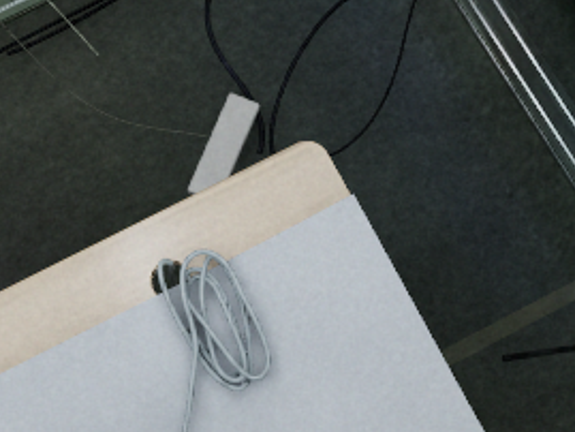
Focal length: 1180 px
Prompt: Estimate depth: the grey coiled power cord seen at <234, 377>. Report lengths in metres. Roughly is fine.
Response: Looking through the camera, the grey coiled power cord seen at <234, 377> is about 1.4 meters away.

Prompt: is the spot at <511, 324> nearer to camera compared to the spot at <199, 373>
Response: No

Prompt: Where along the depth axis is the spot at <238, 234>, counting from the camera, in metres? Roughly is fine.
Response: The z-distance from the camera to the spot at <238, 234> is 1.5 meters.

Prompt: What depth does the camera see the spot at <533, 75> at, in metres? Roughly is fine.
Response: The camera sees the spot at <533, 75> at a depth of 2.2 meters.

